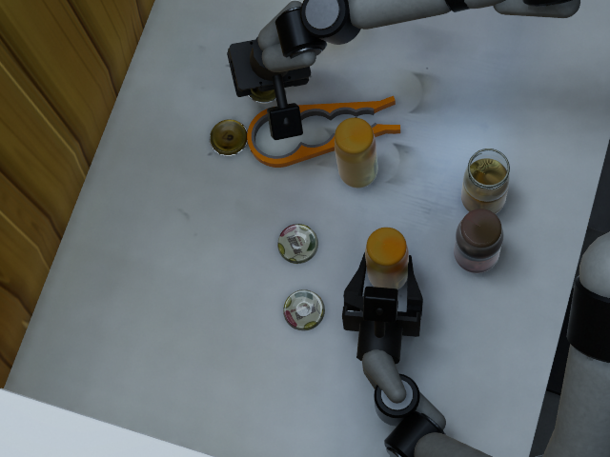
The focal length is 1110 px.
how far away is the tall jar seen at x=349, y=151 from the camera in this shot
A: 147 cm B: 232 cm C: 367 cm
A
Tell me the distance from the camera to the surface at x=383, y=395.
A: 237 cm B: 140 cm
B
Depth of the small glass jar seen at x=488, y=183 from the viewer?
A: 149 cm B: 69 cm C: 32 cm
A
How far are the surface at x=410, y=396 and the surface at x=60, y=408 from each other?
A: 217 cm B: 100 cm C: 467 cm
B
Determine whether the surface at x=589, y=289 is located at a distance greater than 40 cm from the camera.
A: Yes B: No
A
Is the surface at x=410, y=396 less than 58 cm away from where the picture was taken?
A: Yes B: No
B
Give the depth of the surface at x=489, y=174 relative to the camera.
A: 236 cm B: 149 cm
B
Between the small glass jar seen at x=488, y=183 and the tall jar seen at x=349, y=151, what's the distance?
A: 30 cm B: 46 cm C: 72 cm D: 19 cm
D
